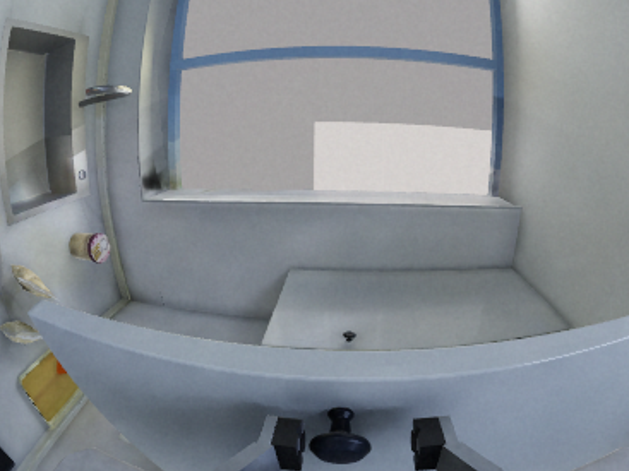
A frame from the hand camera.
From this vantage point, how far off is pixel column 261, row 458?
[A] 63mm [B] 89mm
B
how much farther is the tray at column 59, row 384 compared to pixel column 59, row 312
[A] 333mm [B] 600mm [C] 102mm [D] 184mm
B
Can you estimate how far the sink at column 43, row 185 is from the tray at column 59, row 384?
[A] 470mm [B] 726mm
B
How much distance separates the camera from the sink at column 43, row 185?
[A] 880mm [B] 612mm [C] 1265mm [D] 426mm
A
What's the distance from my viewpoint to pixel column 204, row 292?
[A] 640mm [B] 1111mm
B
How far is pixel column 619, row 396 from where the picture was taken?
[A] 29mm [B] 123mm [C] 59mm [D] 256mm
B
